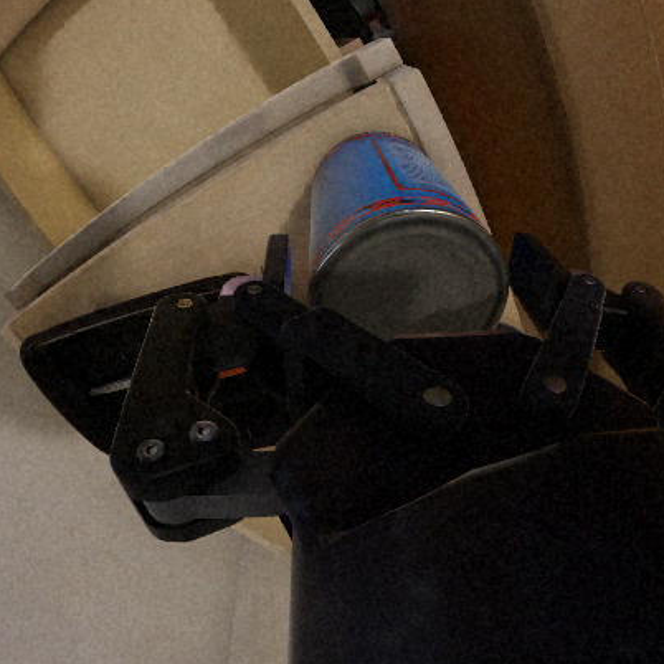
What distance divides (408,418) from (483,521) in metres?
0.036

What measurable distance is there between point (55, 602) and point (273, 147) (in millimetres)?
484

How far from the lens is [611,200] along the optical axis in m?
0.281

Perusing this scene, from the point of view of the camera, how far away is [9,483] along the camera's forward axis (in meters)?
0.336

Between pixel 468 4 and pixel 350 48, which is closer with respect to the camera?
pixel 468 4

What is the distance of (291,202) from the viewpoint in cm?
24.3

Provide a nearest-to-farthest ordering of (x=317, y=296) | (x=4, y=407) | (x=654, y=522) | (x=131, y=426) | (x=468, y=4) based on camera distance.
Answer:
(x=654, y=522) → (x=131, y=426) → (x=317, y=296) → (x=468, y=4) → (x=4, y=407)

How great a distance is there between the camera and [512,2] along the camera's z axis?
0.210 metres

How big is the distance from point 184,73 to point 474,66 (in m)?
0.298

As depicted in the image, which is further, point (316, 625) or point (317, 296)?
point (317, 296)

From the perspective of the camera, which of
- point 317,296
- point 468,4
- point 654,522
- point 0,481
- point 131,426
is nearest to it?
point 654,522

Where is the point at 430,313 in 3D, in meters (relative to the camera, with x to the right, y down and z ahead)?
(0.037, -0.006, 0.156)

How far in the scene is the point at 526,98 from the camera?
28.8 centimetres

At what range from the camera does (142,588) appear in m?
0.444

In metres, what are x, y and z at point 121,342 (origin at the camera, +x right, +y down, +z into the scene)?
(-0.164, 0.013, 0.307)

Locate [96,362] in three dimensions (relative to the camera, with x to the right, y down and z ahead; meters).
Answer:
(-0.198, 0.032, 0.325)

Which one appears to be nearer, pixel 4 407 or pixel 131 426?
pixel 131 426

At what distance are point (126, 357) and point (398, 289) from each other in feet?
0.836

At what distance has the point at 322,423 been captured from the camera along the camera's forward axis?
0.078 meters

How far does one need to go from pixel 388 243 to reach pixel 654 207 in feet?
1.016

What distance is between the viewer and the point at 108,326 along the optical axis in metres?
0.299

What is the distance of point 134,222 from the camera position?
29.3 centimetres

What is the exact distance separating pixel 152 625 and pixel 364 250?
55.3cm
